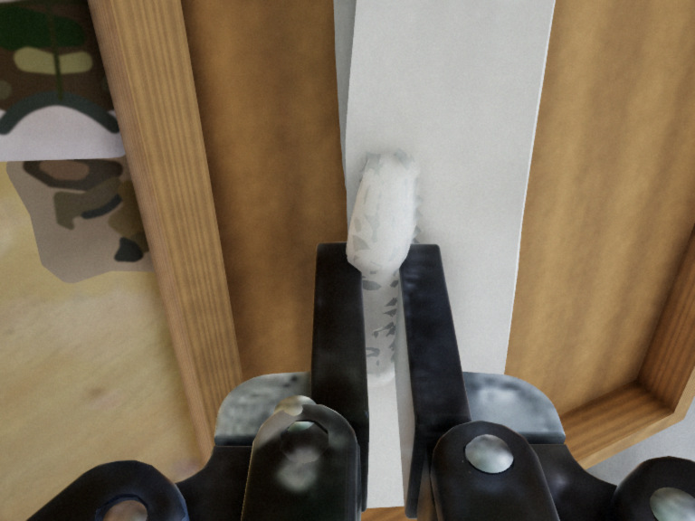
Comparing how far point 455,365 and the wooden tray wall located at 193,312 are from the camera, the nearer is point 455,365.
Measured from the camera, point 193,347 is 11.2 cm away.
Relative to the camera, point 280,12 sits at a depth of 10.5 cm.
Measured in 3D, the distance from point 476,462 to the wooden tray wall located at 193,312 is 5.4 cm.
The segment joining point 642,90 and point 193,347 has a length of 11.6 cm.
